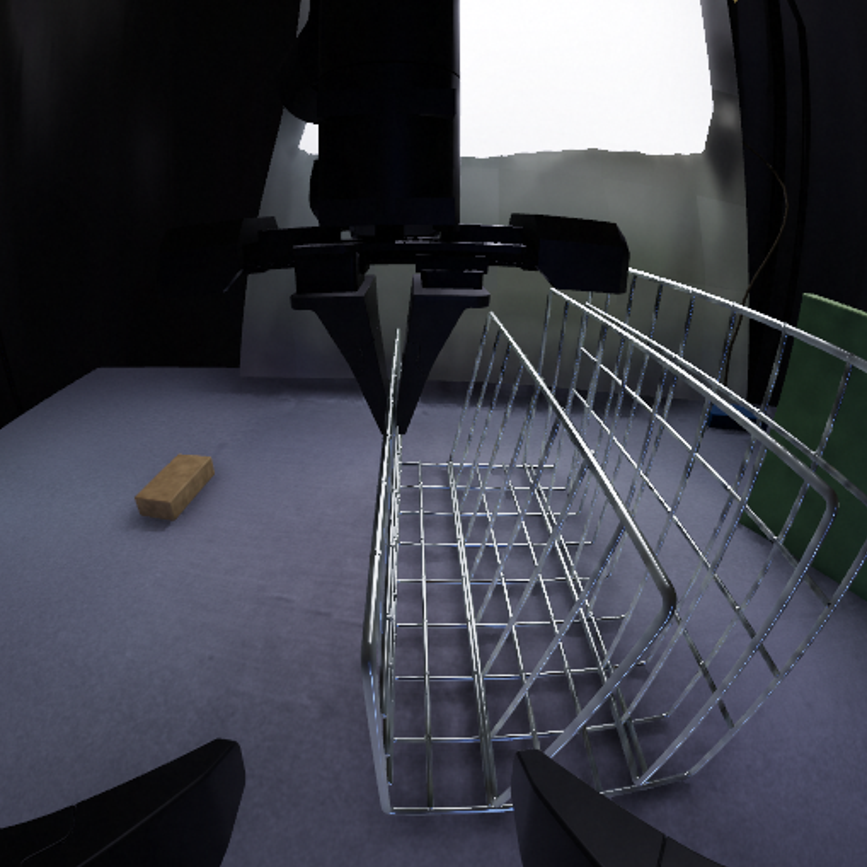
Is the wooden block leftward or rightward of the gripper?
Looks like left.
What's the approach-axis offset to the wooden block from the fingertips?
About 0.215 meters along the axis.
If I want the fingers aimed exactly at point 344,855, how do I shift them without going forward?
You'd go 0.016 meters to the left and 0.076 meters down.
